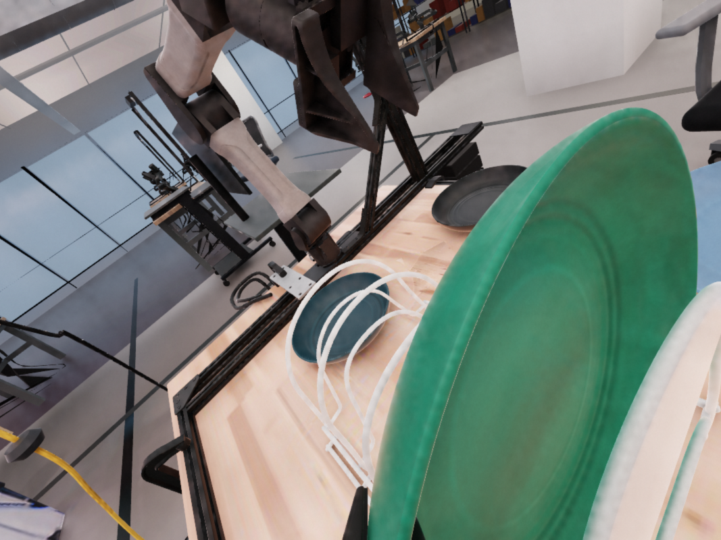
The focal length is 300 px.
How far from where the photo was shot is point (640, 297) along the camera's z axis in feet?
0.618

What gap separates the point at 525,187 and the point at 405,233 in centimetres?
60.1

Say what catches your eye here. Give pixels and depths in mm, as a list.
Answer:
- white wire dish rack (665, 432): 93 mm

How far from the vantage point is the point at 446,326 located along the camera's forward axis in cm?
6.0

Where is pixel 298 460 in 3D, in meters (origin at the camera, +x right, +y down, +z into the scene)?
(-0.080, 0.247, 0.393)

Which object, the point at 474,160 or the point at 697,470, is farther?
the point at 474,160

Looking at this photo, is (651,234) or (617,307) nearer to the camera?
(651,234)

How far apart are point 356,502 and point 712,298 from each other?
13.2cm

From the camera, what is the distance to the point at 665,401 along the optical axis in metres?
0.088

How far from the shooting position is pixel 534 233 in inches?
5.09

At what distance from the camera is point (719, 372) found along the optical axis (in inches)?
6.93

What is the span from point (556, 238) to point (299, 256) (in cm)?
180.0

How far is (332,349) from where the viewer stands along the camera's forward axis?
0.503 metres

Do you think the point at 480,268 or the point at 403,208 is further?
the point at 403,208

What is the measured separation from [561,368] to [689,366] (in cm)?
6.9

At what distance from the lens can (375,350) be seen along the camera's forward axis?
1.514 feet

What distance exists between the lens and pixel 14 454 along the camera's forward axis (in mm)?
608

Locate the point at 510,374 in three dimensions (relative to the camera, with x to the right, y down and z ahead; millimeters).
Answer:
(68, 47, 133)
